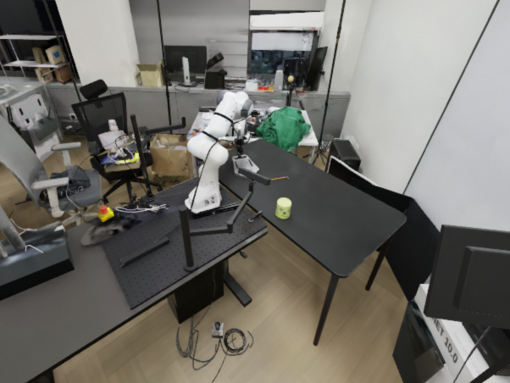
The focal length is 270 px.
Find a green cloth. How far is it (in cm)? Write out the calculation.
Pixel: (279, 121)
Edge pixels: (267, 117), (304, 136)
Apparent size = √((304 − 267)² + (136 − 117)²) = 42 px
Real size ≈ 40.9 cm
Distance = focal length × real size / apparent size = 270 × 40.9 / 42 = 262.9 cm
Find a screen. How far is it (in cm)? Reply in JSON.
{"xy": [186, 57], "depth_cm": 343.9}
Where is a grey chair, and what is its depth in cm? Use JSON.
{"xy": [27, 170], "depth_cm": 219.0}
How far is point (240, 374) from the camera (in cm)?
160.4
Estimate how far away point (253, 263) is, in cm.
225.0
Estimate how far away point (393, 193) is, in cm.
202.4
